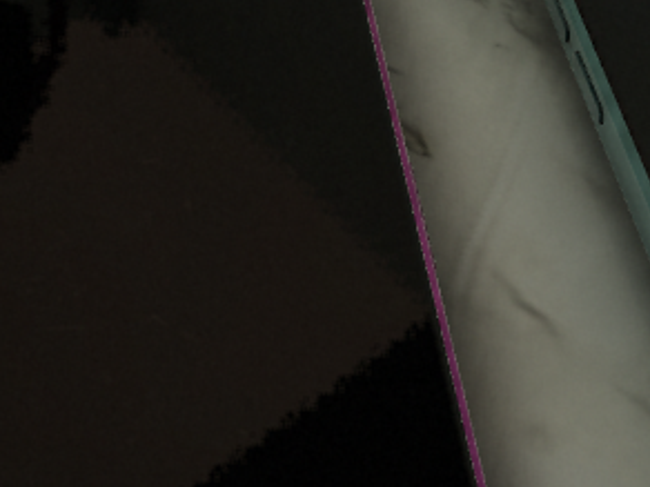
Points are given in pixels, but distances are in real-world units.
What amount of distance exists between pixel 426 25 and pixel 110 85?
4.6cm

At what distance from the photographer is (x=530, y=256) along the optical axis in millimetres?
210

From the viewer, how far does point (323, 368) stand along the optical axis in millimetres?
188

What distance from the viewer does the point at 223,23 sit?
0.712 feet

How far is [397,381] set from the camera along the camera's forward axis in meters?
0.187

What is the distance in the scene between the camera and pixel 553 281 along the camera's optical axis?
0.681ft

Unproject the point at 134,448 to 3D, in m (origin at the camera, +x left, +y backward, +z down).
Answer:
(0.020, -0.182, 0.022)

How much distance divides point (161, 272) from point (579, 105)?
0.208 ft

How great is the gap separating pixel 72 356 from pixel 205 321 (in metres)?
0.015

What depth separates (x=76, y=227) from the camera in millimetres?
199

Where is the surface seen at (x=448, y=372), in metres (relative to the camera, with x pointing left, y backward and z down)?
(-0.014, -0.188, 0.014)

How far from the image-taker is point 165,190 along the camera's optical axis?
202 millimetres

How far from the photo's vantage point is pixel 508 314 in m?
0.205

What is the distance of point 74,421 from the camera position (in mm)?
184

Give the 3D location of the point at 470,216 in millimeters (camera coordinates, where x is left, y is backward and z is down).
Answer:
(-18, -213, -3)
